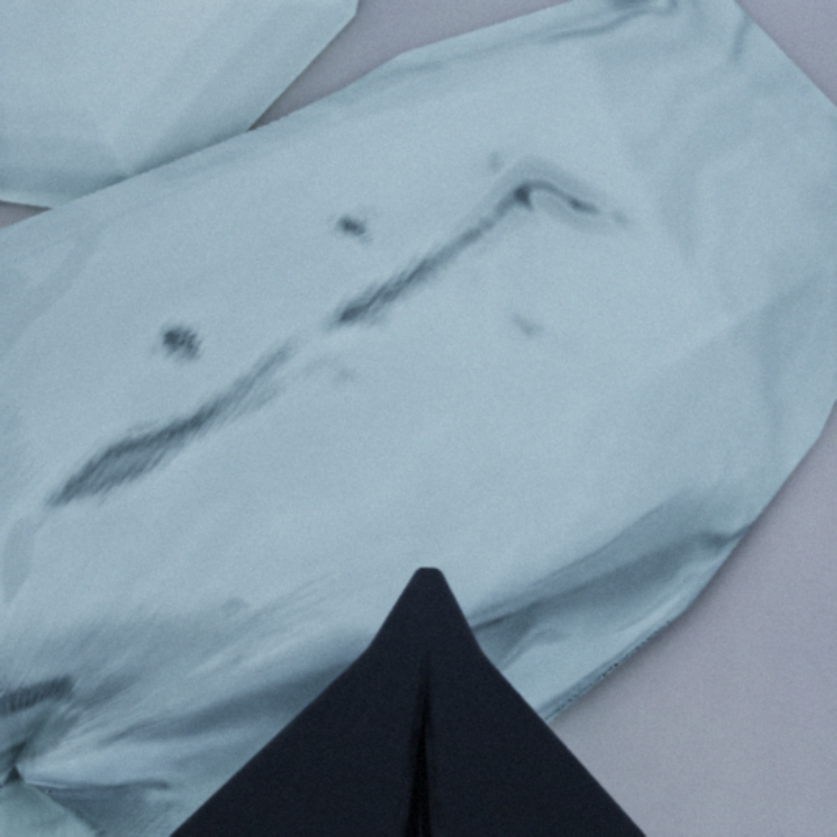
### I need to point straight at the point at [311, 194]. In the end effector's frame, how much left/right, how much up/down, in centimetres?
Move the gripper 5.6 centimetres left and 5.6 centimetres up.

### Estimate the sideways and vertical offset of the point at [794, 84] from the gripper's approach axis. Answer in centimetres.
To center the point at [794, 84] on the tool axis, the gripper moves 19.2 centimetres right and 10.5 centimetres up.

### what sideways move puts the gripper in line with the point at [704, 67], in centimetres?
Looks like 13.6 centimetres right.

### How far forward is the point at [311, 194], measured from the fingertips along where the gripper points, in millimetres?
Something like 186 millimetres.

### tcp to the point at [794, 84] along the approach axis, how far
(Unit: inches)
Estimated 11.4 inches.

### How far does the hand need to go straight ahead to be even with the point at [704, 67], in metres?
0.274 metres more.

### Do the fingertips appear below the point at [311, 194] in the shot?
Yes.

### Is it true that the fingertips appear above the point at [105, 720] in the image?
Yes.

